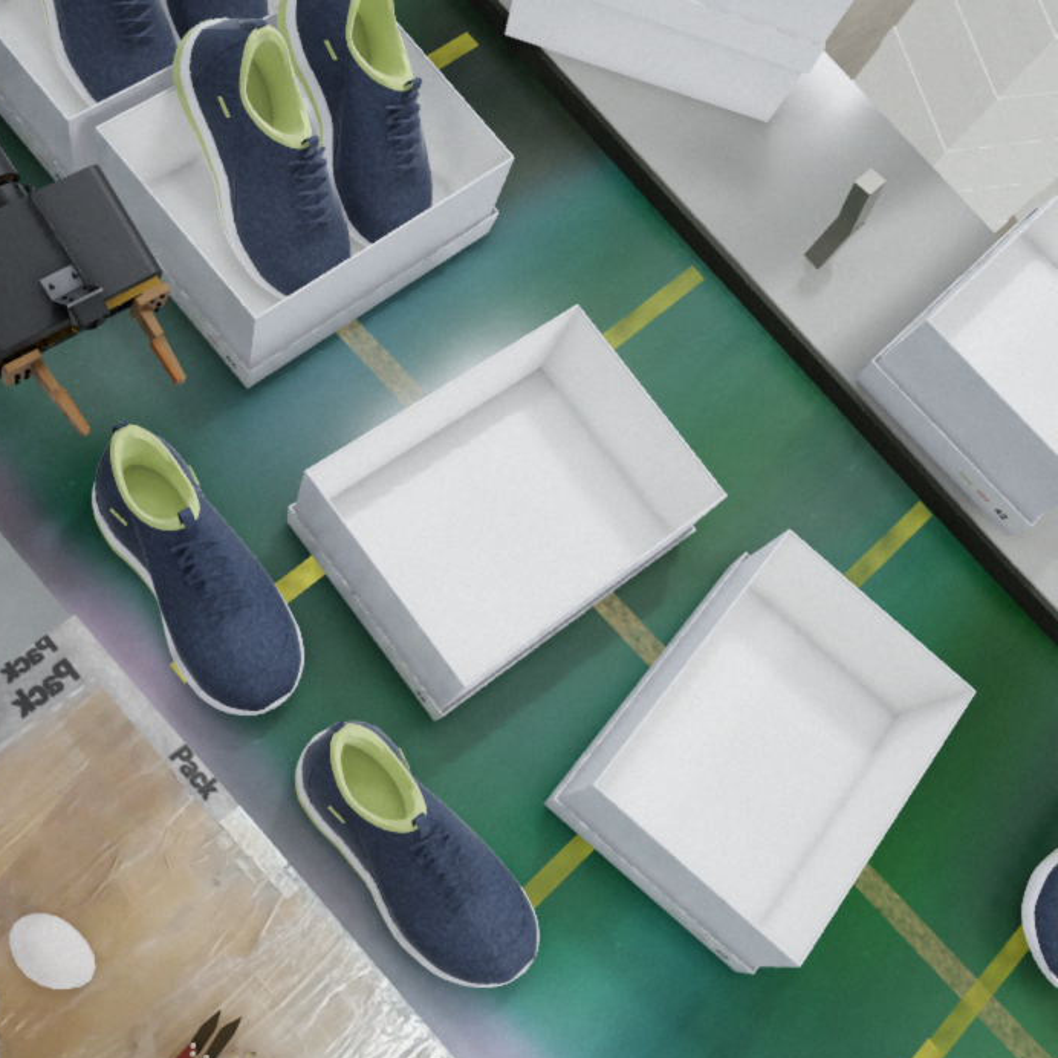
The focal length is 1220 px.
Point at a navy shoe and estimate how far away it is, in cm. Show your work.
Position in the image: (370, 792)
Edges: (308, 744), (517, 976)
Span in the image = √((517 - 308)² + (976 - 744)²) = 312 px
True span ≈ 25.5 cm
Depth = focal length · true span / span in the image = 1220 · 25.5 / 312 = 99.7 cm
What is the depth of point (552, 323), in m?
1.096
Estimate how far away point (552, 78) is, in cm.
130.3
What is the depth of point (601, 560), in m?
1.168
